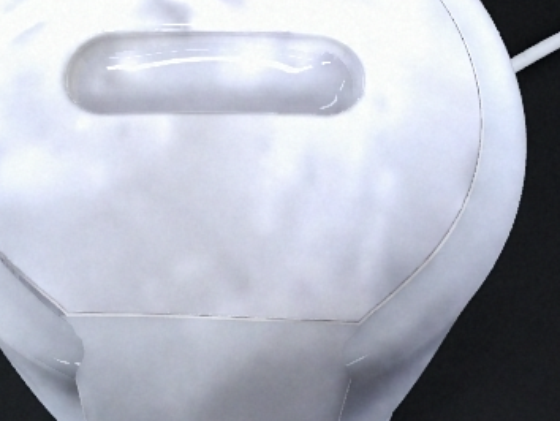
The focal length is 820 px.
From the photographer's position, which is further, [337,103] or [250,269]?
[337,103]

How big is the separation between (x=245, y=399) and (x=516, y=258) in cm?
23.1

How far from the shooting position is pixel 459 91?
16.1 centimetres

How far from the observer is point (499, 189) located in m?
0.154

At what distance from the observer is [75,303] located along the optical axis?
140 mm

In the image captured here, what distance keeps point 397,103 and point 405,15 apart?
0.072ft

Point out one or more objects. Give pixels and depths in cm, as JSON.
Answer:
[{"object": "white electric kettle", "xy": [158, 265], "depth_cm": 14.2}]

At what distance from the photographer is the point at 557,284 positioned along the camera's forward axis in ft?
1.113

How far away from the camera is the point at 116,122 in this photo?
0.150 metres

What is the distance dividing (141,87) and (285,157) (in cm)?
3.8

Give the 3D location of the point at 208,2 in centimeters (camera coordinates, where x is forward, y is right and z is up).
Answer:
(16.1, -1.4, 4.1)

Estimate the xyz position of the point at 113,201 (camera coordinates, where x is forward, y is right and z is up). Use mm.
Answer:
(145, -30, 2)

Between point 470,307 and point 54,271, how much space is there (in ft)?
0.739

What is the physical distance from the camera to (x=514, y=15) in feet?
1.291

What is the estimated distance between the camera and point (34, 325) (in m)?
0.139

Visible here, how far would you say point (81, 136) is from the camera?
14.9 cm
